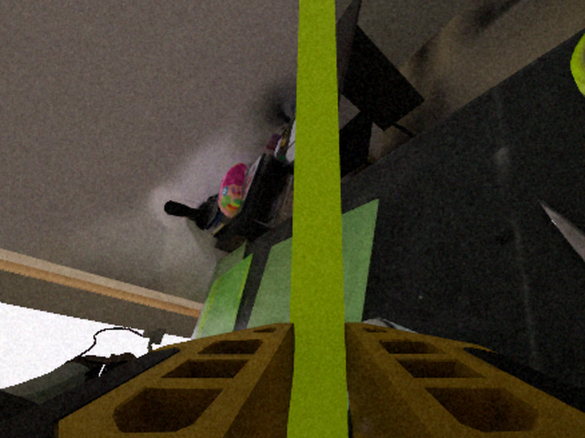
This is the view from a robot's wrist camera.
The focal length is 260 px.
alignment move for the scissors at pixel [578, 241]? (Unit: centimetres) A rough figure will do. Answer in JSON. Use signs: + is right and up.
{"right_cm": 16, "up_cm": 1}

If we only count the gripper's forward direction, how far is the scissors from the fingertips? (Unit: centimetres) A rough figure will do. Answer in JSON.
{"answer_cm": 9}

